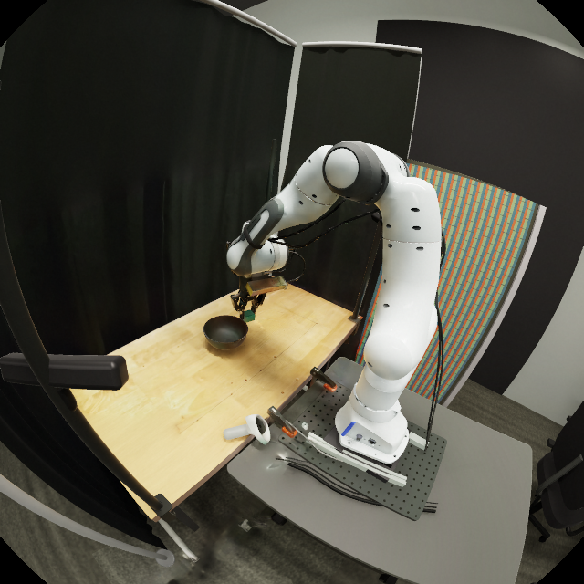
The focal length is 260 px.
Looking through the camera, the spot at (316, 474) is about 55.1 cm away.
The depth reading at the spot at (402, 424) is 58.0 cm.
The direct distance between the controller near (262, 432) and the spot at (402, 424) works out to 37.5 cm.
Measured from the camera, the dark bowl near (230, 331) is 101.5 cm away.
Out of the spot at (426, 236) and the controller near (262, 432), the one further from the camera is the controller near (262, 432).
